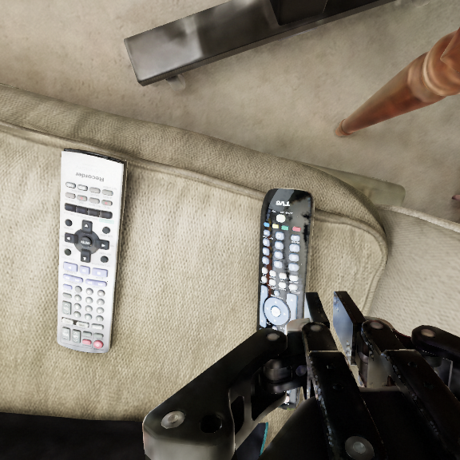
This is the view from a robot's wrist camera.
In this camera frame, the fingers aim at pixel (x=1, y=184) once they move up.
Aligning the claw with pixel (x=53, y=446) in the gripper frame takes 223 millimeters to the left and 165 millimeters down.
For the fingers to line up with the silver remote seen at (x=89, y=290), the hand should shift 196 millimeters to the left.
Relative to the end effector, pixel (x=176, y=289) falls on the left.
